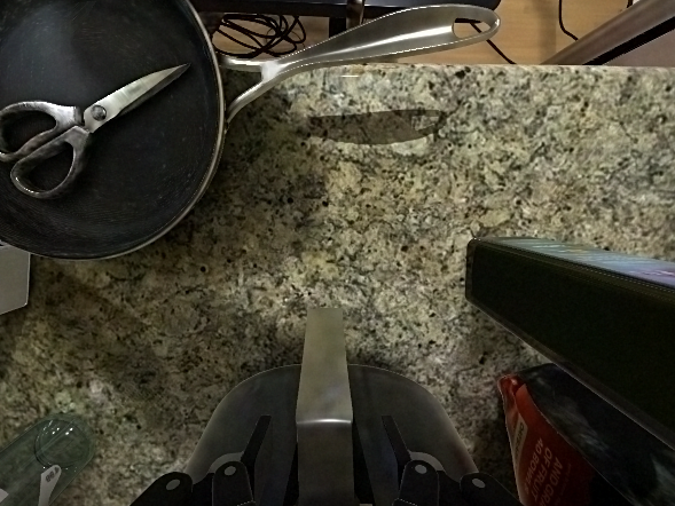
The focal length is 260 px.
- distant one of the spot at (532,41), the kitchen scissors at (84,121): The spot at (532,41)
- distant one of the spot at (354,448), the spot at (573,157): The spot at (573,157)
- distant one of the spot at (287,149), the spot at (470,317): The spot at (470,317)
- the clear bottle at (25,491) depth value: 10 inches
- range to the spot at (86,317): 11 inches
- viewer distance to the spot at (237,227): 11 inches
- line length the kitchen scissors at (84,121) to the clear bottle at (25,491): 14 inches
